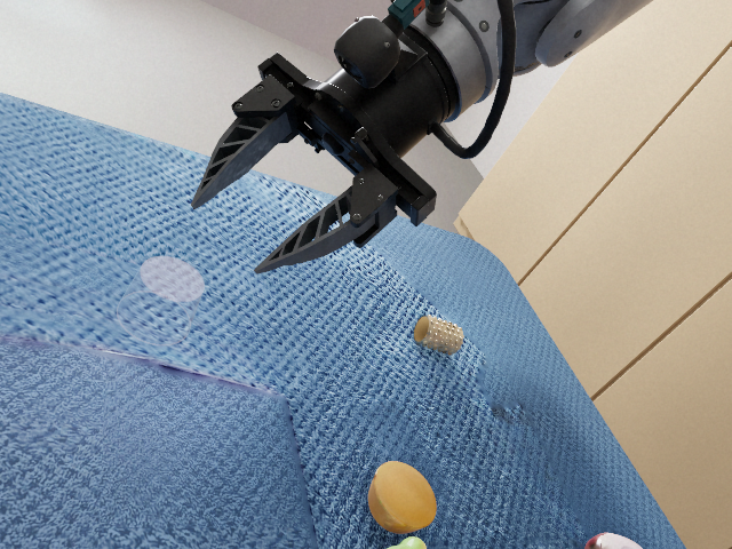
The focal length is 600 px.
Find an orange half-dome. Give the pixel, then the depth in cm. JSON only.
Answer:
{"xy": [390, 495], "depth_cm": 32.1}

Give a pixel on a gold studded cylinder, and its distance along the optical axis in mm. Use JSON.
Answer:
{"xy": [447, 335], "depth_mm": 465}

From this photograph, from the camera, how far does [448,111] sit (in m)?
0.38

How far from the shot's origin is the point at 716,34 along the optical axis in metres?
1.80

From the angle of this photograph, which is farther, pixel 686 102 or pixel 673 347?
pixel 686 102

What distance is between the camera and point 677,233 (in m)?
1.77

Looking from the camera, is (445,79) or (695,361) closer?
(445,79)

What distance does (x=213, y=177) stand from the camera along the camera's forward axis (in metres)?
0.36

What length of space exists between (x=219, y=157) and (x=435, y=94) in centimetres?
13.6

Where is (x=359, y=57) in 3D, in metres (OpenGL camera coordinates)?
(-0.003, 0.111, -0.307)

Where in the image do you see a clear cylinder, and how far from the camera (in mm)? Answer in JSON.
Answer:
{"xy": [156, 320], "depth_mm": 328}

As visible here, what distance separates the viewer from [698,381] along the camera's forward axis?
1.63 metres

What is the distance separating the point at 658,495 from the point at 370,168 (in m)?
1.68

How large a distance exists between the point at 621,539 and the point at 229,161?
0.34 m

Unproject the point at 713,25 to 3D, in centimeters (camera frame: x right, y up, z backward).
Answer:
(105.0, 75.2, -181.5)

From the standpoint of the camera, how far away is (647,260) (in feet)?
6.01

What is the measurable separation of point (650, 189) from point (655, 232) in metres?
0.15

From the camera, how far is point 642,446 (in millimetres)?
1723

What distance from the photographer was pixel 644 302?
1812mm
